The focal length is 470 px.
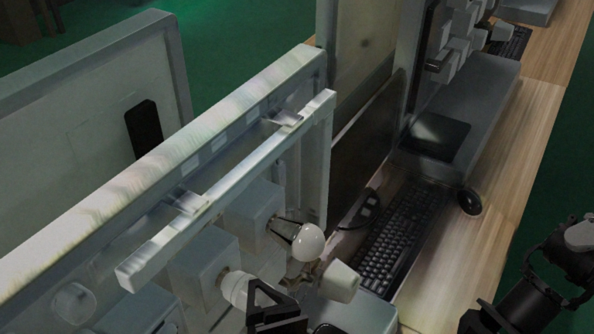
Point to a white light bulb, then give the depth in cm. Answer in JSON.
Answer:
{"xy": [237, 288], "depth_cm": 63.6}

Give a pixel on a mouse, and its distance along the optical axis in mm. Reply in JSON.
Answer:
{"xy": [465, 199], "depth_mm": 1438}

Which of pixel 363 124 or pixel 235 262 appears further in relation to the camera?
pixel 363 124

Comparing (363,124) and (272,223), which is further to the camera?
(363,124)

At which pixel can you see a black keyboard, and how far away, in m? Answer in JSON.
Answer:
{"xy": [382, 280], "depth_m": 1.228}

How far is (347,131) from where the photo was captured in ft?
3.710

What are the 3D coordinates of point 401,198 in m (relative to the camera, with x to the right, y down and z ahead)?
(0.323, 0.097, 1.459)

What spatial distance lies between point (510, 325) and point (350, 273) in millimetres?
412

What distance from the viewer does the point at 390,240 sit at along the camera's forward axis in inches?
52.39

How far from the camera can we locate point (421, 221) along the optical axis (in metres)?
1.383

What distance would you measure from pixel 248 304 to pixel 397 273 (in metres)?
0.753

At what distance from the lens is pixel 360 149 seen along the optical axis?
49.41 inches

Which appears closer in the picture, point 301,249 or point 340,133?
point 301,249

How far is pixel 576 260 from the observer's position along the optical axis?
21.94 inches

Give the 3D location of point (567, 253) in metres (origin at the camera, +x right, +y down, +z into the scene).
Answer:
(0.325, 0.104, 0.569)

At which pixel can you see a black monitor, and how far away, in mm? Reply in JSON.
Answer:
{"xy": [372, 126], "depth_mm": 1282}

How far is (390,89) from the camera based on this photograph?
4.307 ft

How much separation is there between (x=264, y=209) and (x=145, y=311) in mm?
223

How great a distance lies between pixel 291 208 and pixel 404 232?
55.1 centimetres

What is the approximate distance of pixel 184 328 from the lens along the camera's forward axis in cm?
63.4

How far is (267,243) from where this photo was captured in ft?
2.515
